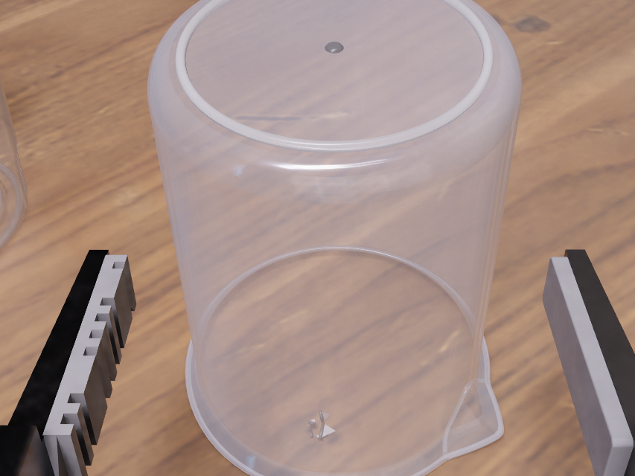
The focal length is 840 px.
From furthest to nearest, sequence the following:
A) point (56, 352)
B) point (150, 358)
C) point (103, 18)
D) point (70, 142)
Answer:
1. point (103, 18)
2. point (70, 142)
3. point (150, 358)
4. point (56, 352)

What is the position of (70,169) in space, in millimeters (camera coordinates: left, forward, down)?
(80, 274, -22)

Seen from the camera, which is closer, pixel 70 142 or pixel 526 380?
pixel 526 380

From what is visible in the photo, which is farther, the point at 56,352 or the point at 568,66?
the point at 568,66

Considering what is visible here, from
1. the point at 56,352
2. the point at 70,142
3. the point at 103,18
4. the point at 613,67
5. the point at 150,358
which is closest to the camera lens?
the point at 56,352

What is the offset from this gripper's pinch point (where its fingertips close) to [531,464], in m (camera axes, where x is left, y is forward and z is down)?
(-0.047, 0.038, 0.046)

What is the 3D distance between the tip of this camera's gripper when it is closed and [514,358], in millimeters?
80

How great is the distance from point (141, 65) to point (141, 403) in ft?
0.483

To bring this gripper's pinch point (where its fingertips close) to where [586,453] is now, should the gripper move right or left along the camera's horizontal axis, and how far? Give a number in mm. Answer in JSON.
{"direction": "right", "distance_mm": 60}

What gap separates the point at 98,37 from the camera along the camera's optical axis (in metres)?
0.326

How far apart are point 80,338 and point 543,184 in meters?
0.170

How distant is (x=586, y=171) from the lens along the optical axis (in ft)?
0.877

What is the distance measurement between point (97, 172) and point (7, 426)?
0.534 ft

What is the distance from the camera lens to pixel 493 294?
0.233 metres

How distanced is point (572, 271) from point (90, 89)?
207 mm

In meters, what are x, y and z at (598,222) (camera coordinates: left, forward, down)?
(-0.084, 0.252, -0.005)

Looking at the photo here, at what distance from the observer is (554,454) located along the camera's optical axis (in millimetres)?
199

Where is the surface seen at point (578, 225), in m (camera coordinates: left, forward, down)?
(-0.078, 0.251, -0.004)

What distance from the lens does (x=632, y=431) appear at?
121 millimetres

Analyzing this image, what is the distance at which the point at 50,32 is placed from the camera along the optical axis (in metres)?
0.330

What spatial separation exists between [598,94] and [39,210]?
0.629ft

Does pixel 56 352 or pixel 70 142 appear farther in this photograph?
pixel 70 142

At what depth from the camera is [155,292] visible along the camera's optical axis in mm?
237

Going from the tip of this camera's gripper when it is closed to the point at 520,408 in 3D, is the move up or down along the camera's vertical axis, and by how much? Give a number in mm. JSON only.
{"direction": "down", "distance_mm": 35}

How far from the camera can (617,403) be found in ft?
0.413

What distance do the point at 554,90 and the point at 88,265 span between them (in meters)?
0.199

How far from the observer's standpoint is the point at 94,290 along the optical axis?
5.81 inches
